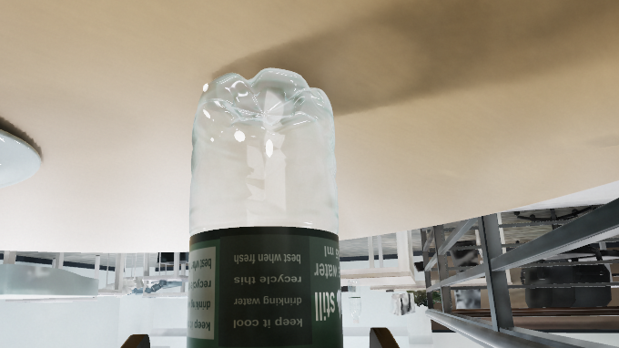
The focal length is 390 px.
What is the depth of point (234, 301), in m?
0.13
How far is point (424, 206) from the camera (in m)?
0.39
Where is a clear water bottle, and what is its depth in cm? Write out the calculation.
Location: (259, 215)
Endpoints: (188, 263), (340, 268)
Span in pixels = √((340 − 188)² + (268 − 263)²) = 152 px
Actual span ≈ 5.7 cm
Depth = focal length × actual span ÷ span in pixels = 390 × 5.7 ÷ 152 = 14.6 cm
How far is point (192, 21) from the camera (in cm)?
12.9
